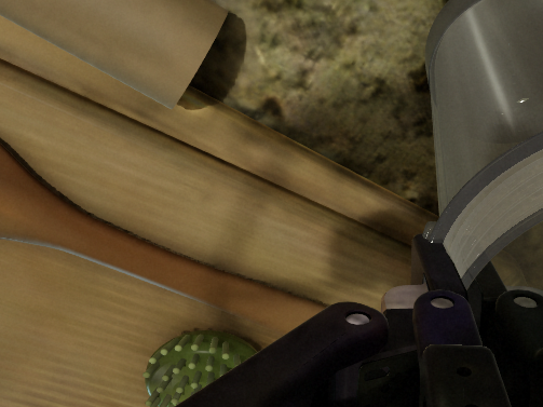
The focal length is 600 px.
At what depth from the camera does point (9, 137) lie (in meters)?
0.280

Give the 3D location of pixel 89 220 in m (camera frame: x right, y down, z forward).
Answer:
(-0.084, 0.008, 0.297)

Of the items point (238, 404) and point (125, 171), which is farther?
point (125, 171)

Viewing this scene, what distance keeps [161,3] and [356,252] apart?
151 mm

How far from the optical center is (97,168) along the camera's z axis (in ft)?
0.940

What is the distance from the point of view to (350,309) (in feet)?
0.402

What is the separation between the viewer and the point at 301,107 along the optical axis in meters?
0.295

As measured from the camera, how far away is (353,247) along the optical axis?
0.303 metres

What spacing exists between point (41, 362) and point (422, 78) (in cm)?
27.1

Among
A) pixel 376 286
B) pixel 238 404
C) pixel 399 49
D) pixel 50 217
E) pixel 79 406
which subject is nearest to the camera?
pixel 238 404

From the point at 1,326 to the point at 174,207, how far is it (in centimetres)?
13.5

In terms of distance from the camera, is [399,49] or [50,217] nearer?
[399,49]

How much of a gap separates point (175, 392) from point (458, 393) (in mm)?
279

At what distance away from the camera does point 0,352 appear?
1.217 ft

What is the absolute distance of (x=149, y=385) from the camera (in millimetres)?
349

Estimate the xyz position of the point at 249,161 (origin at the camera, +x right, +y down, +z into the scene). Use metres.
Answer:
(-0.010, -0.021, 0.298)

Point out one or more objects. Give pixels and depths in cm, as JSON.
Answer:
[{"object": "brown tube", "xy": [102, 3], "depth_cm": 22.5}]

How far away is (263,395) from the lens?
3.91 inches
